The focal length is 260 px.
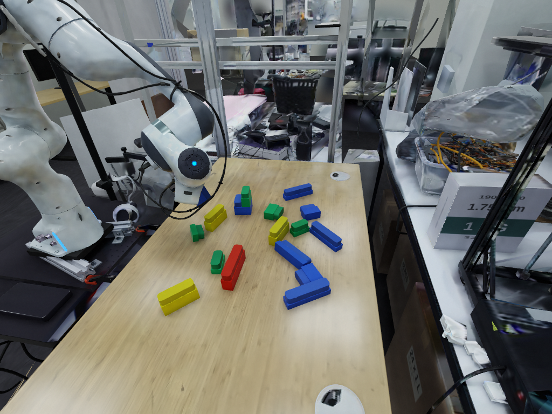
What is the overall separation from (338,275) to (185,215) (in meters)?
0.62

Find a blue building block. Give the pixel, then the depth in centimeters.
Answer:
(317, 291), 68.3 centimeters

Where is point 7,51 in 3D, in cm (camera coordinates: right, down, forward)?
(-59.7, -34.6, 58.0)

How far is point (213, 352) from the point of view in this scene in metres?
0.60

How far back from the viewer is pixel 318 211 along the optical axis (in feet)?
3.18

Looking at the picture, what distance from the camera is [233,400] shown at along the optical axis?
520mm

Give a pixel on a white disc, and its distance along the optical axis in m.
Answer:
(348,404), 0.505 m

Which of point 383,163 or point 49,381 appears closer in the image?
point 49,381

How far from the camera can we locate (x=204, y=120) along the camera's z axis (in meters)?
0.61

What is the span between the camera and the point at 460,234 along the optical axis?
70.5 centimetres

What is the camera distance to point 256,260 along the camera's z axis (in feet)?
2.71

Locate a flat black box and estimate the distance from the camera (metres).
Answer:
(21, 302), 0.764 metres

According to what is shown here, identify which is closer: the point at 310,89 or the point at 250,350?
the point at 250,350

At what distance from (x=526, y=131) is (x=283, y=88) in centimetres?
177.7

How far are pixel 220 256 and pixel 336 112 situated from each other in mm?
904

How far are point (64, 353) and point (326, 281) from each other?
0.65 meters

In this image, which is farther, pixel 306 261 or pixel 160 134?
pixel 306 261

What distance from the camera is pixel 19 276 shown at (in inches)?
33.45

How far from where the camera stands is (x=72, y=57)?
1.685 ft

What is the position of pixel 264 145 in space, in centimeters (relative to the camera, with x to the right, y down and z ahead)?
(-6.4, -35.5, 151.4)
